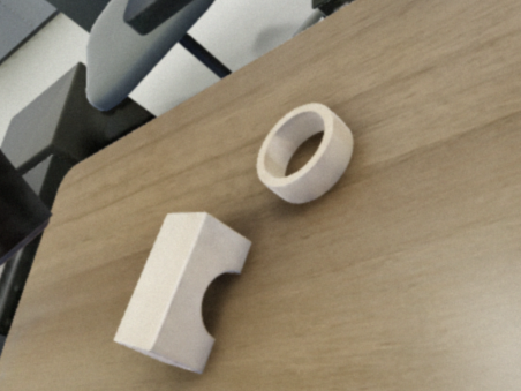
Question: Teleop here, how wide is the wooden ring located at (308, 186) so I can set the jaws? I need it in m. No need to be exact. Return JSON.
Answer: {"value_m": 0.04}

Question: I'd like the distance from the camera to the wooden ring located at (308, 186). I need it in m. No need to be exact. Return JSON.
Answer: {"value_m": 0.25}

